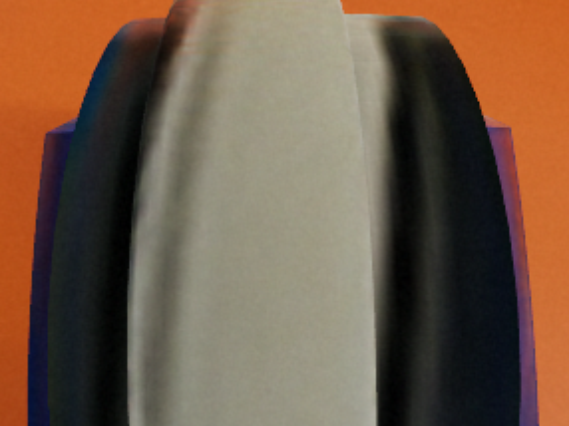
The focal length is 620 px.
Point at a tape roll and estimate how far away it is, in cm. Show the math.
Position in the image: (295, 134)
Opposite edges: (47, 332), (519, 332)
Apparent size = 519 - 47 = 472 px
True size ≈ 2.7 cm
Depth = focal length × true size / apparent size = 620 × 2.7 / 472 = 3.5 cm
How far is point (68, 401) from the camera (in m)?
0.033
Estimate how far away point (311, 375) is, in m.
0.030
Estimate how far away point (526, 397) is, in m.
0.064
